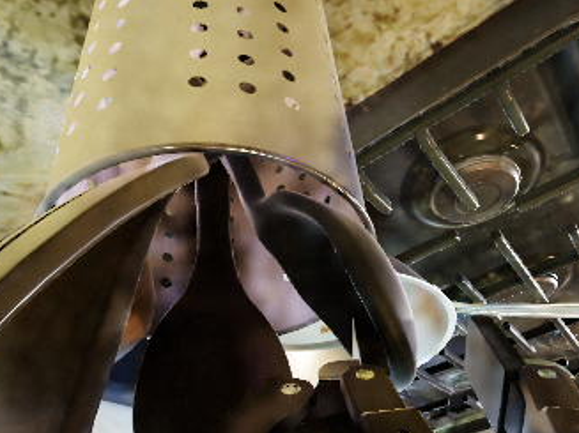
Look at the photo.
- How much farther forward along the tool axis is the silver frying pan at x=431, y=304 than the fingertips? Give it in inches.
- 12.1 inches
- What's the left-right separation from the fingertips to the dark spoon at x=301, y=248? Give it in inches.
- Left 1.6 inches
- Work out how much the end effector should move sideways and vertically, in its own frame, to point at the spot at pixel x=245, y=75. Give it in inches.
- Left 2.3 inches; up 3.4 inches
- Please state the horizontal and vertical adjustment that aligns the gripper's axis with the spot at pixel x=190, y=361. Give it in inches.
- Left 3.5 inches; down 0.9 inches
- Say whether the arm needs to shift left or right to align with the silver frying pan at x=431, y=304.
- Right
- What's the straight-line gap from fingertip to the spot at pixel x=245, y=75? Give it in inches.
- 4.2 inches
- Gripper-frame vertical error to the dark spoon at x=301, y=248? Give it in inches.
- Up 0.9 inches
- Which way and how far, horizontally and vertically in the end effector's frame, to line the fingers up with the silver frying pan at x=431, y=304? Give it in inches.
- Right 2.7 inches; down 4.1 inches
